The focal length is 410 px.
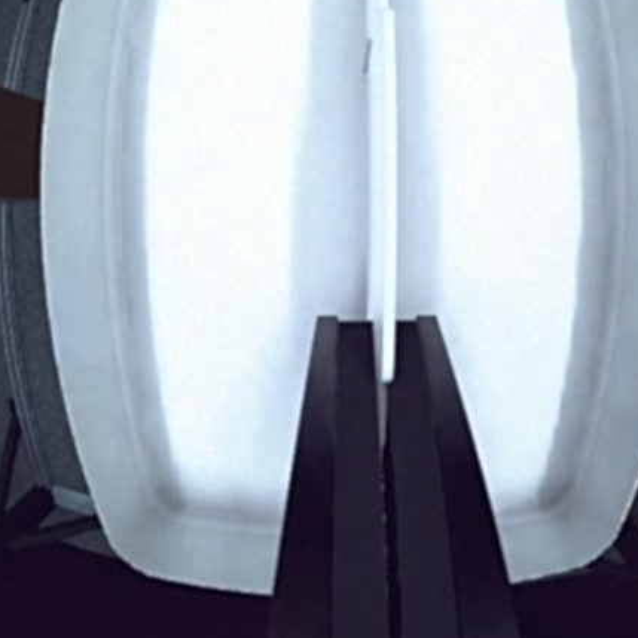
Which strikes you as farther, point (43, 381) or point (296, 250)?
point (43, 381)

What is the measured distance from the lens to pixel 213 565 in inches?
4.38

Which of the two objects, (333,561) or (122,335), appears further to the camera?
(122,335)

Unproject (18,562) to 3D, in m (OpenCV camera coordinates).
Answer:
(-1.194, 0.977, 1.108)

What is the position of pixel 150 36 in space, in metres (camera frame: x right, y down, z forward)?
(-0.054, -0.085, 0.097)

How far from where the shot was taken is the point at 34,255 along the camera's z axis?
991mm

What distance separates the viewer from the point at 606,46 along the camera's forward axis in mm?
83

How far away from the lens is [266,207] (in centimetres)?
10.8

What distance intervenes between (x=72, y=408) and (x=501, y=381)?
0.123 meters

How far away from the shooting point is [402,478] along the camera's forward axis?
0.197 ft

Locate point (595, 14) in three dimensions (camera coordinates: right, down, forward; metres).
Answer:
(0.088, -0.097, 0.083)

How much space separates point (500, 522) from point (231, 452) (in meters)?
0.096

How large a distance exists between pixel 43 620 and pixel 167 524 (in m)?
1.560

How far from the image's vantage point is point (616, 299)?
100 mm

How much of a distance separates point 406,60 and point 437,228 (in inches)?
1.93

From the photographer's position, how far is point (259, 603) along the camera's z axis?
113.8 cm

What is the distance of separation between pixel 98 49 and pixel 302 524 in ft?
0.408

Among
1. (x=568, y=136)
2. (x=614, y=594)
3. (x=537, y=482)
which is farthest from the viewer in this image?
(x=614, y=594)

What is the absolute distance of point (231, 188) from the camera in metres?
0.108

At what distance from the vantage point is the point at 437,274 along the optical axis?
0.359ft

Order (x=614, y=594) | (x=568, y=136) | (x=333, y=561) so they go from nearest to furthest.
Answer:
(x=333, y=561) < (x=568, y=136) < (x=614, y=594)

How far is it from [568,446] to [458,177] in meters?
0.100

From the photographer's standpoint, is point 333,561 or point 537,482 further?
point 537,482
